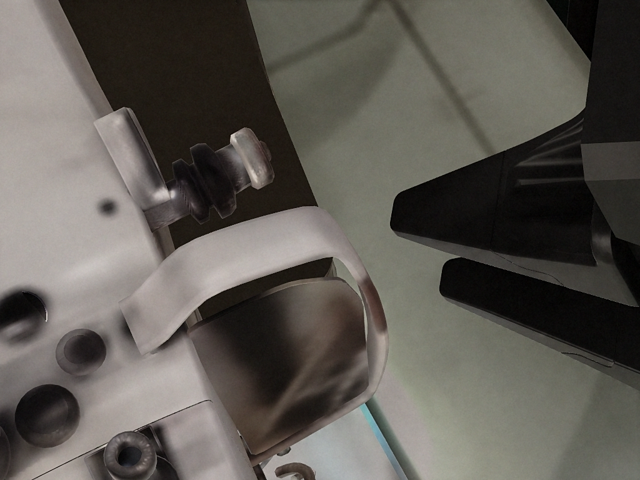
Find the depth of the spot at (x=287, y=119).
The spot at (x=287, y=119) sits about 62.3 cm away.

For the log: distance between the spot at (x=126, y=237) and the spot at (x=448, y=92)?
28.2 cm or so.

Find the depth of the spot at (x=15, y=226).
It's 35.8 cm away.

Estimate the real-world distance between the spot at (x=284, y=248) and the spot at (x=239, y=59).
approx 20.5 cm

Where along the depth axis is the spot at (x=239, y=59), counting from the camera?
It's roughly 53.6 cm from the lens.

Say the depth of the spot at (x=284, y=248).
Maybe 34.0 cm.

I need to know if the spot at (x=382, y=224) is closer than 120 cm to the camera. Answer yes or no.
Yes.

